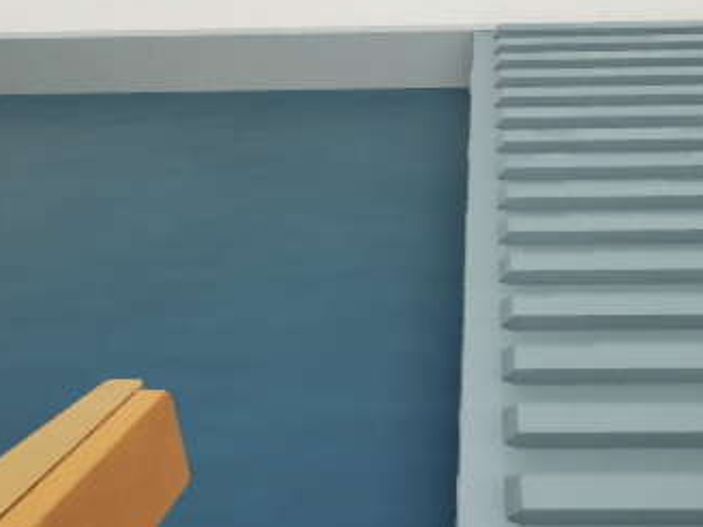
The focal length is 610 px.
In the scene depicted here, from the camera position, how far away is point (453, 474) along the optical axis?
18.6 cm

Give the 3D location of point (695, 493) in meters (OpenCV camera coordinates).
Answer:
(0.080, 0.053, 0.124)

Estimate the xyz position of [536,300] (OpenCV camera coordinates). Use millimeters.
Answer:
(59, 12, 184)

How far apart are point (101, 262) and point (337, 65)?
197mm

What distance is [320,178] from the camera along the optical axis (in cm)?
34.2

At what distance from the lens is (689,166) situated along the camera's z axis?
23.2 cm

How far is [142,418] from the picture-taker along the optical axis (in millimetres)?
66

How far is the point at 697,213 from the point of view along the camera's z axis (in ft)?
0.70

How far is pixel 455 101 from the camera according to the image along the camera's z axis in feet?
1.30

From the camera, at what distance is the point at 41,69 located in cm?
46.3

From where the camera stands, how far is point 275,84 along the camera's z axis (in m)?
0.44

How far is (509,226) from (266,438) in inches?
4.42

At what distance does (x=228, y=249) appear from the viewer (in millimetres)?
303

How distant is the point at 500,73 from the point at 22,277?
24.3 centimetres

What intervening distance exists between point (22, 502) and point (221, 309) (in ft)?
0.71

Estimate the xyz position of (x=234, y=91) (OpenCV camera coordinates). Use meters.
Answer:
(-0.068, -0.108, 0.445)
